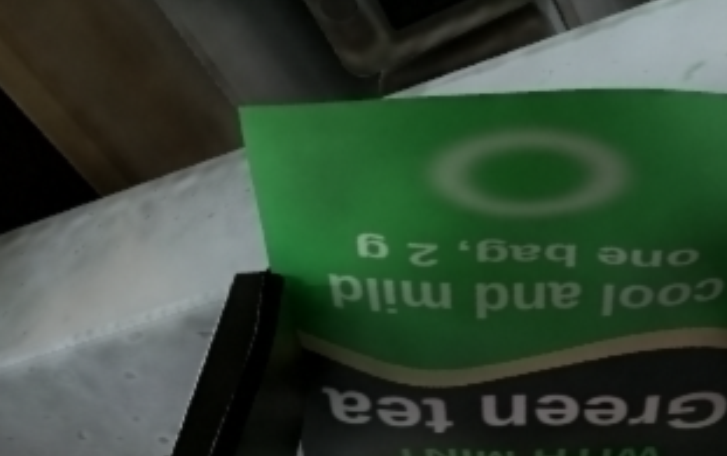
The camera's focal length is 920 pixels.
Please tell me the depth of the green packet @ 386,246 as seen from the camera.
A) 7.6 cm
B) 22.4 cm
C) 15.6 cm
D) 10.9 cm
D)
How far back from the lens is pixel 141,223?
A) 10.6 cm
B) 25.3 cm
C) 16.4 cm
C)
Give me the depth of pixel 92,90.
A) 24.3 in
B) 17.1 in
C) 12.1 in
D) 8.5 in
D)
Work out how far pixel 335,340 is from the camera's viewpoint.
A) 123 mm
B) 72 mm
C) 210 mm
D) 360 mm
A)
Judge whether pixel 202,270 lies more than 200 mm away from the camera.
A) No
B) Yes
A)
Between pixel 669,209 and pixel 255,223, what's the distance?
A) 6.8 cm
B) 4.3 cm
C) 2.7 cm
A)
